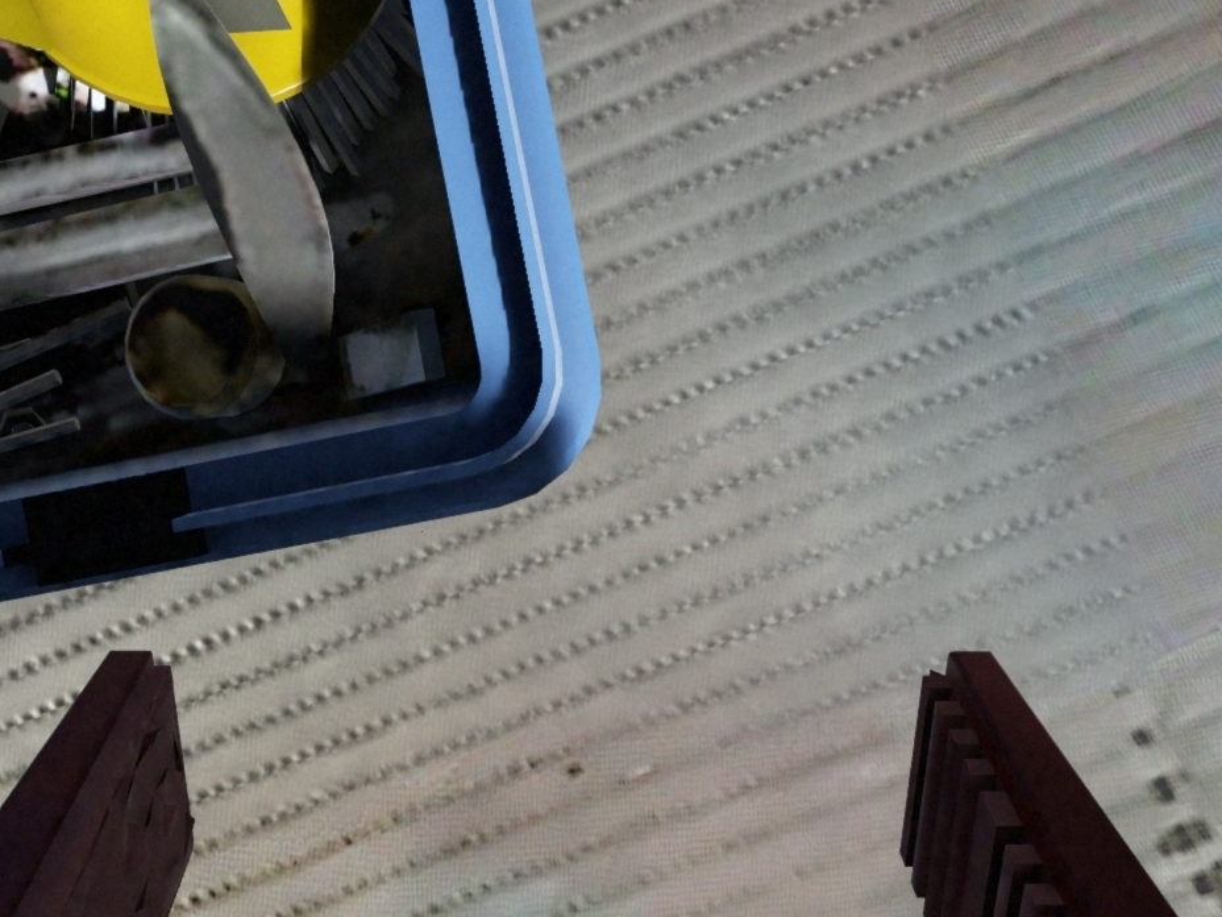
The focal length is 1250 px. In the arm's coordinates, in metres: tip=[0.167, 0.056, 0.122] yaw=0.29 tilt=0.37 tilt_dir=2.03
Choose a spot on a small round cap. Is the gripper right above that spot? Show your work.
Small round cap: at (192, 336)
Going straight down, the gripper lands at: (598, 536)
Error right in the picture ≈ -0.072 m
Error up in the picture ≈ 0.045 m
Picture right, in the arm's axes = (cos(yaw), sin(yaw)) = (cos(0.29), sin(0.29)) = (0.958, 0.286)
Picture up, in the arm's axes = (-sin(yaw), cos(yaw)) = (-0.286, 0.958)
Move = error right × picture right + error up × picture up = -0.072 × (0.958, 0.286) + 0.045 × (-0.286, 0.958) = (-0.082, 0.023) m
New position = tip + move = (0.167, 0.056) + (-0.082, 0.023) = (0.085, 0.079) m
Length of the move = √((-0.082)² + 0.023²) = 0.085 m
Lined up (within 0.02 m)? 0.085 ≥ 0.02, so no
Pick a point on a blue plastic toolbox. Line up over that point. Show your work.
Blue plastic toolbox: at (483, 171)
Going straight down, the gripper lands at: (598, 536)
Error right in the picture ≈ -0.014 m
Error up in the picture ≈ 0.066 m
Picture right, in the arm's axes = (cos(yaw), sin(yaw)) = (cos(0.29), sin(0.29)) = (0.958, 0.286)
Picture up, in the arm's axes = (-sin(yaw), cos(yaw)) = (-0.286, 0.958)
Move = error right × picture right + error up × picture up = -0.014 × (0.958, 0.286) + 0.066 × (-0.286, 0.958) = (-0.032, 0.059) m
New position = tip + move = (0.167, 0.056) + (-0.032, 0.059) = (0.135, 0.115) m
Length of the move = √((-0.032)² + 0.059²) = 0.067 m
Lined up already (within 0.02 m)? 0.067 ≥ 0.02, so no
